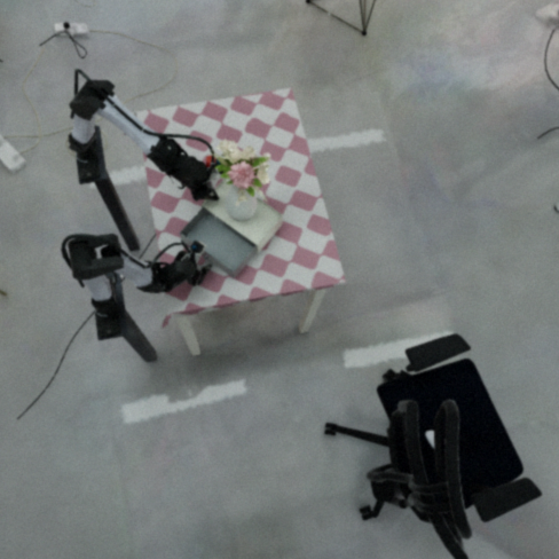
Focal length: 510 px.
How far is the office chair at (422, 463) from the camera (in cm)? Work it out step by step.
Physical size: about 55.4 cm
Edge pixels: (372, 488), (502, 424)
Size in the image = sqrt((502 - 372)^2 + (488 - 424)^2) = 145 px
Distance = focal length * physical size / size in the image = 510 * 55.4 / 145 = 194.9 cm
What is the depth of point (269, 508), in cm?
226.5
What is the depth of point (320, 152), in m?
2.81
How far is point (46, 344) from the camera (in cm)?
240.9
